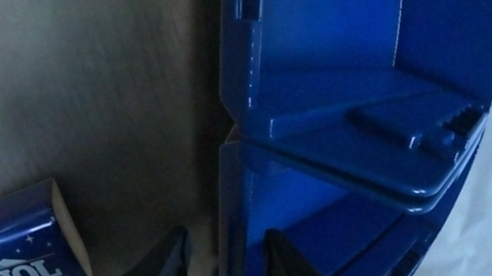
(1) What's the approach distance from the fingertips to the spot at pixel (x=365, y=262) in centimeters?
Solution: About 2.2 centimeters
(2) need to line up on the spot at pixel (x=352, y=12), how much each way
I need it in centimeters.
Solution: Right by 6.6 centimeters, then up by 8.6 centimeters
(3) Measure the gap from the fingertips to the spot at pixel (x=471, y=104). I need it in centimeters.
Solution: About 15.0 centimeters
